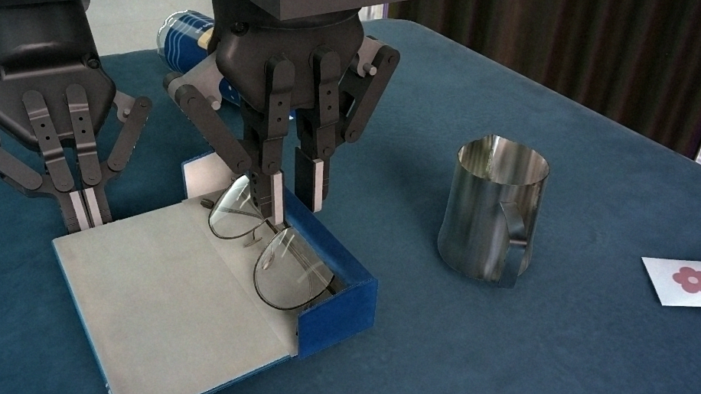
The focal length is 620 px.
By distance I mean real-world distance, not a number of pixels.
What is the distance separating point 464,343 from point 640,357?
107 mm

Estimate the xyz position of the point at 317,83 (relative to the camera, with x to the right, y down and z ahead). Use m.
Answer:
(-0.017, -0.059, 0.322)

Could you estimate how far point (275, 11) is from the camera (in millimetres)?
222

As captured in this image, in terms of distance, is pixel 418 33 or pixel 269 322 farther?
pixel 418 33

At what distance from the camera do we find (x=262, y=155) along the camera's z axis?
331 mm

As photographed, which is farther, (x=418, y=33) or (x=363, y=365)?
(x=418, y=33)

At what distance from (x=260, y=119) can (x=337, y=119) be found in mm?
42

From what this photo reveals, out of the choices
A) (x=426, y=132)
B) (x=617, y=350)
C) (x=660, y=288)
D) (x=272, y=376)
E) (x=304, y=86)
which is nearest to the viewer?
(x=304, y=86)

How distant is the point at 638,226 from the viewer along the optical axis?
49.3 centimetres

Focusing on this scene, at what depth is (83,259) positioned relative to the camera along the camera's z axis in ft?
1.228

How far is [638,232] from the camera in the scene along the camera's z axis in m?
0.486

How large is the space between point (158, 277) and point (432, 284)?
0.178m

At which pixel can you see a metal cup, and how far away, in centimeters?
(513, 172), 44.2 centimeters

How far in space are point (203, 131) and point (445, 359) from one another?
19.1 centimetres

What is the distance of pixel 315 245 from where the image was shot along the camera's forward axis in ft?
1.131

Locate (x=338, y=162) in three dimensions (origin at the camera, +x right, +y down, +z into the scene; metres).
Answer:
(-0.011, -0.031, 0.548)

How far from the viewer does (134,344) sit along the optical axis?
0.323 m

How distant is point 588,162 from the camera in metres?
0.575
